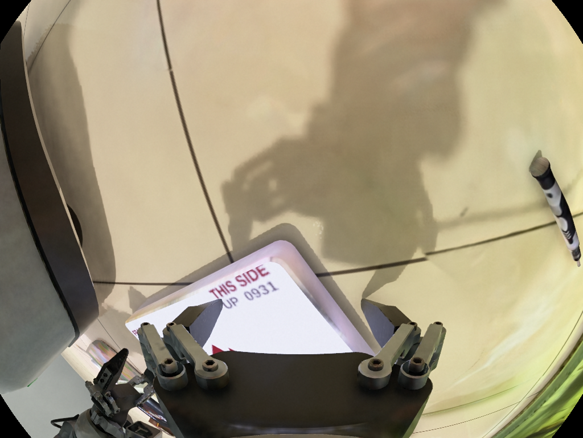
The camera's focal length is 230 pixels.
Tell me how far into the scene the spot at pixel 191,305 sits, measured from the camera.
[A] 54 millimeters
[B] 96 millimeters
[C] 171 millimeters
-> [C] 171 millimeters
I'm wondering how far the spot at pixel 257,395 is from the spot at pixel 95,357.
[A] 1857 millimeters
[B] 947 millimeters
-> [B] 947 millimeters
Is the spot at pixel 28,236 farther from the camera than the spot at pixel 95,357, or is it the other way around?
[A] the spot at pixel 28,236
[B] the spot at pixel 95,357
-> [B] the spot at pixel 95,357
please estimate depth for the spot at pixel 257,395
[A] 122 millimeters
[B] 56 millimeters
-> [B] 56 millimeters
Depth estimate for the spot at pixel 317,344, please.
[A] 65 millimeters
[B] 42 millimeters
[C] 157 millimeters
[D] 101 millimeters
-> [C] 157 millimeters
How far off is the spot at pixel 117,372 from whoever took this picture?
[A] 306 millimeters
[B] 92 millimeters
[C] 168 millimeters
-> [C] 168 millimeters
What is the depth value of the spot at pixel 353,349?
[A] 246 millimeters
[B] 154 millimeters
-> [B] 154 millimeters
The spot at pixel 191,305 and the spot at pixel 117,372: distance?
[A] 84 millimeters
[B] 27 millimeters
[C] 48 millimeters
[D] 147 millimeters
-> [D] 147 millimeters
